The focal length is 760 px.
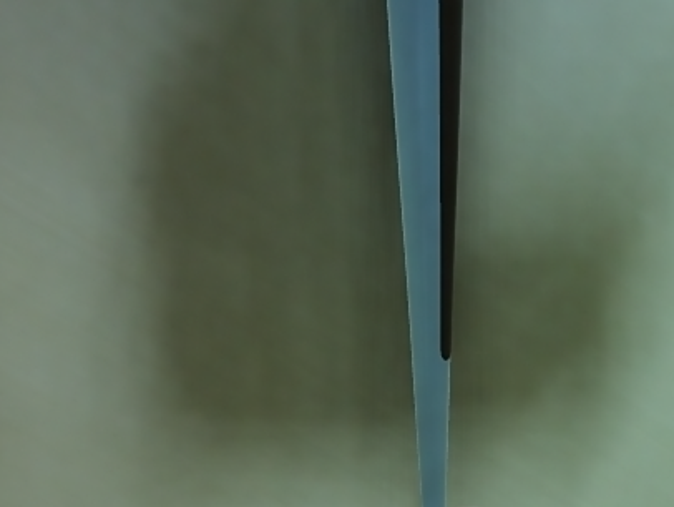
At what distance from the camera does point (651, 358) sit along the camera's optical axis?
16.5 centimetres

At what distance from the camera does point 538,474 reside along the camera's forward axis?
175mm

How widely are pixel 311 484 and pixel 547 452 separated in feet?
0.18

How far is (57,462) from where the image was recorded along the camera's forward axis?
174 mm

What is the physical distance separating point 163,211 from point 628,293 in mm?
100

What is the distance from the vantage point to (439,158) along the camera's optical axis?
0.418 ft

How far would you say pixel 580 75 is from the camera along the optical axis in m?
0.15

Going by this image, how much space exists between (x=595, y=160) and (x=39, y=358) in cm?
12.2

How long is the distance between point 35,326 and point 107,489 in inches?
1.61

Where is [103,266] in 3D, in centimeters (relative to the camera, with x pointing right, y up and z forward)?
(-4.6, -0.3, 15.9)

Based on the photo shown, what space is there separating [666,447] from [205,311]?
112 mm

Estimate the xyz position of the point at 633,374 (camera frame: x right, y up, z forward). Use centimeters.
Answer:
(6.8, -2.8, 16.7)

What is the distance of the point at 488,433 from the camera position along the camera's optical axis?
0.563 ft

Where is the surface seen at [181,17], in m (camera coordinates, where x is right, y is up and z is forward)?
(-0.028, 0.043, 0.144)

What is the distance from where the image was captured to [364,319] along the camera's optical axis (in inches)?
6.40

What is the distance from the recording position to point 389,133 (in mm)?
150

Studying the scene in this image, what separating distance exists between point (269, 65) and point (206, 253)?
4.0 centimetres

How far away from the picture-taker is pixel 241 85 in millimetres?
148
